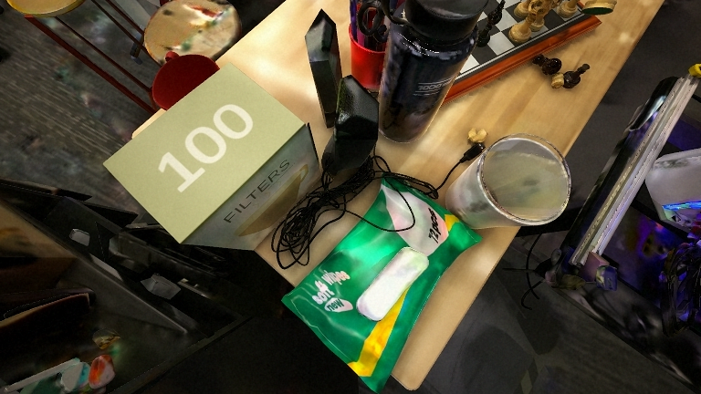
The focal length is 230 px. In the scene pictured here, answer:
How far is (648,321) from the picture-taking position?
44.8 centimetres

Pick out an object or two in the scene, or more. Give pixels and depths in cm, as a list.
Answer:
- pale green box (205, 171): 21.8 cm
- black angular block (318, 55): 23.8 cm
- frosted cup (543, 191): 27.9 cm
- dark water bottle (404, 103): 29.9 cm

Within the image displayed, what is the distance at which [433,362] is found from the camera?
0.32 metres

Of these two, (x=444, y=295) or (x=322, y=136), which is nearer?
(x=444, y=295)

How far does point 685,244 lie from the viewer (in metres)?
0.43

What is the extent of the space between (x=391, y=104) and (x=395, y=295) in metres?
0.25

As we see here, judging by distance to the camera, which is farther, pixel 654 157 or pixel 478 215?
pixel 654 157

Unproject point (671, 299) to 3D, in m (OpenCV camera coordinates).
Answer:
(0.576, 0.184, 0.422)

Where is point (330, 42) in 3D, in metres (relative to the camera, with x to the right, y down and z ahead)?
(-0.021, -0.164, 0.249)

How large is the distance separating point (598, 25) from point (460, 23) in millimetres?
478

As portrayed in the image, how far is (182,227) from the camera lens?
0.20 m

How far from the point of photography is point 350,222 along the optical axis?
363 millimetres

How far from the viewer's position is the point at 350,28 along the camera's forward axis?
13.90 inches

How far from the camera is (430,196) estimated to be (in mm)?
365

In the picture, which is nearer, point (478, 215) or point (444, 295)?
point (478, 215)

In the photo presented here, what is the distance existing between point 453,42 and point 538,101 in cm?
30.5

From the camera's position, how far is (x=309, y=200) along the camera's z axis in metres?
0.36

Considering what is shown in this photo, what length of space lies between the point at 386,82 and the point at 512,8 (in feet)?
1.21
